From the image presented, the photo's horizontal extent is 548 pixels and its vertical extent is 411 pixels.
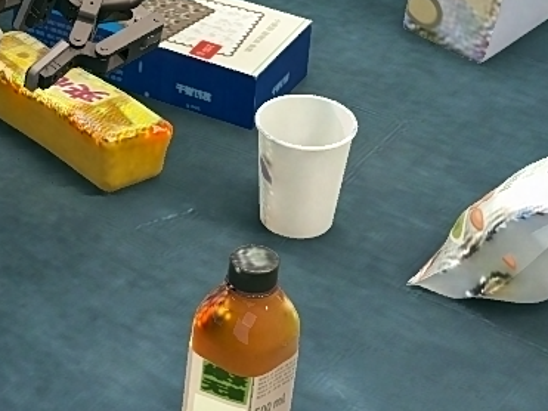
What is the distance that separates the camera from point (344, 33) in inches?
91.56

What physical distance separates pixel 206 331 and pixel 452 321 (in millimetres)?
327

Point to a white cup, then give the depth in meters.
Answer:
(290, 172), 2.036 meters

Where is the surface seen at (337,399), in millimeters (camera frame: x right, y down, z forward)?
(43, 131, 1914)

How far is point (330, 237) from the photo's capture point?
2076 mm

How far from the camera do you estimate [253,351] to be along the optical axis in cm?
171.0

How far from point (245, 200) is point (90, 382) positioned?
0.840 ft

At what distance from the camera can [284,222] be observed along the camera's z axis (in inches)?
81.30

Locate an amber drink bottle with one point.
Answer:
(232, 410)

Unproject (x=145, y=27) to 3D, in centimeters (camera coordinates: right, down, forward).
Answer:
(-8.8, -12.2, 194.2)

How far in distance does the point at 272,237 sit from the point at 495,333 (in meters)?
0.186

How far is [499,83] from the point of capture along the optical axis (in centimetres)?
227.9

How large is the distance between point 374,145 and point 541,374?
11.81 inches

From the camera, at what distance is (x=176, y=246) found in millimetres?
2051

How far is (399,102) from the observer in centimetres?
224.2

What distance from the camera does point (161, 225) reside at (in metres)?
2.071
